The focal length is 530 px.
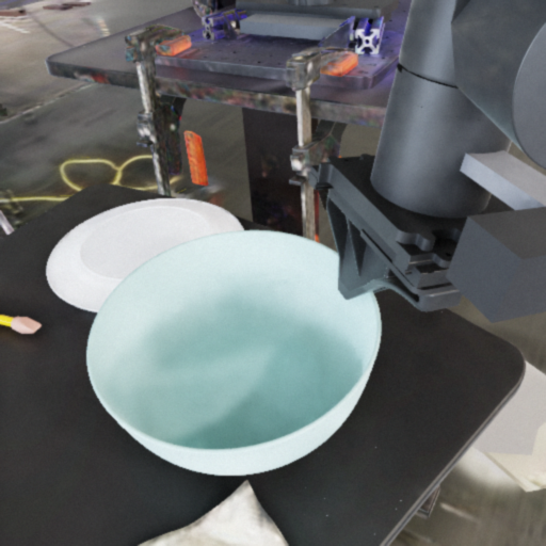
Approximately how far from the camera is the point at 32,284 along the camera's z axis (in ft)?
1.604

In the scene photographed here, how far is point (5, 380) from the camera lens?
39.6 cm

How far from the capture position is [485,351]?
1.282 ft

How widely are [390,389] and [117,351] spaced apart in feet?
0.609

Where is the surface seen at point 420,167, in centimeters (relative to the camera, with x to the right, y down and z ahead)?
(6.3, -4.5, 22.8)

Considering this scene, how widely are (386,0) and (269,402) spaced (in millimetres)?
524

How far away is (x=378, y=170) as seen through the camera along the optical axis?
24.9 centimetres

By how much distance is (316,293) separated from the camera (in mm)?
377

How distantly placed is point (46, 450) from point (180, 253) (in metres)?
0.156

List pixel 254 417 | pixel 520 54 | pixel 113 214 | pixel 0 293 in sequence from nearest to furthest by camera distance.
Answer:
pixel 520 54 → pixel 254 417 → pixel 0 293 → pixel 113 214

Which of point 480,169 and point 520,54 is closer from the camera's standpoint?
point 520,54

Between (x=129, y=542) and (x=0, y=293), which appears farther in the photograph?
(x=0, y=293)

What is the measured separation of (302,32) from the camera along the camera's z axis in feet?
2.049

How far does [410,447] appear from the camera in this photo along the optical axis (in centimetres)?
33.1

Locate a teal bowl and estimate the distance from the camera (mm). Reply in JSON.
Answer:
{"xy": [224, 347], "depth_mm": 384}

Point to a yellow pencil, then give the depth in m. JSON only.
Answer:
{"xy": [21, 326], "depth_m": 0.427}

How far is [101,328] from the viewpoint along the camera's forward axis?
325 mm

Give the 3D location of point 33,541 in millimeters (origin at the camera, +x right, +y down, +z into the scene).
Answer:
(-134, 151, 297)
